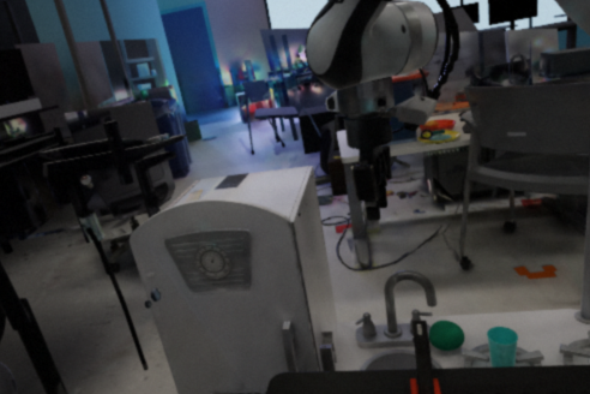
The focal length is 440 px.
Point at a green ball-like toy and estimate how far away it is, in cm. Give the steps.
Pixel: (452, 333)
Edge pixels: (447, 320), (447, 350)
Size in pixels = 350 − 320 = 30 px
Actual size ≈ 5.7 cm
Depth = focal length × actual size / size in pixels = 440 × 5.7 / 30 = 83.6 cm
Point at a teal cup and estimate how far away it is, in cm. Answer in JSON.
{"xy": [503, 357], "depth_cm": 76.1}
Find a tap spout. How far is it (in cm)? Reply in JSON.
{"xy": [428, 293], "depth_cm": 85.6}
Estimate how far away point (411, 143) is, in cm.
194.8
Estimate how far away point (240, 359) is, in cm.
72.2
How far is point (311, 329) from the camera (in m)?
0.690
